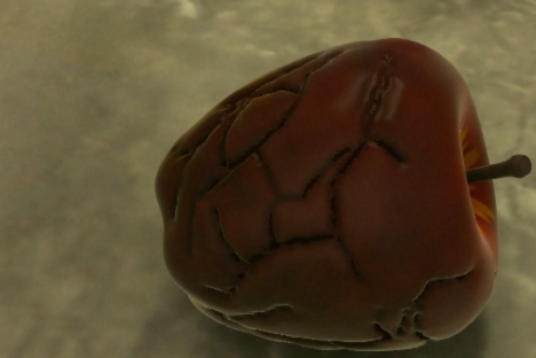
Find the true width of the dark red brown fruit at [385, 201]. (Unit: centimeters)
6.9 centimeters

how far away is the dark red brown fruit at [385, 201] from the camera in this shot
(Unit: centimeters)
54.7 centimeters

